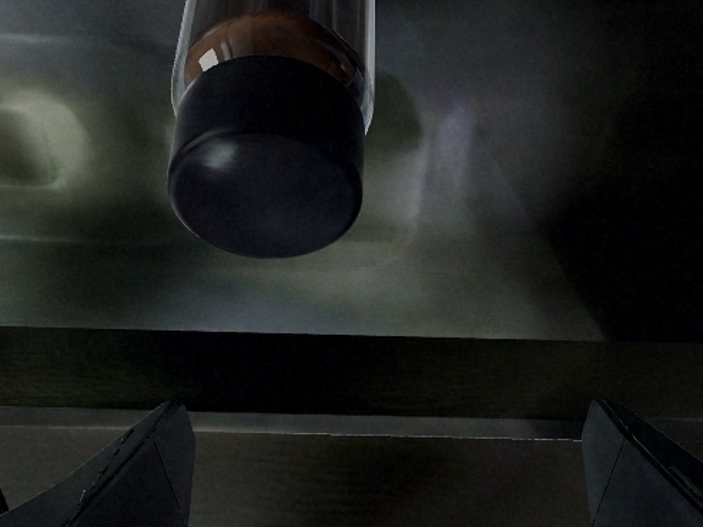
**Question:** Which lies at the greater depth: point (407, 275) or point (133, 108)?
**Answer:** point (407, 275)

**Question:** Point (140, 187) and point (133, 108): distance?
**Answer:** 0.03 meters

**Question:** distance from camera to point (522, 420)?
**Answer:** 0.35 meters

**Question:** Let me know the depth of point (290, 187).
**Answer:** 0.18 meters

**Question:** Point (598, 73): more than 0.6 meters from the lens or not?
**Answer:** no

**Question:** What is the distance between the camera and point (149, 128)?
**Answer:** 0.30 meters

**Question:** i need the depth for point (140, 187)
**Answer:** 0.31 meters

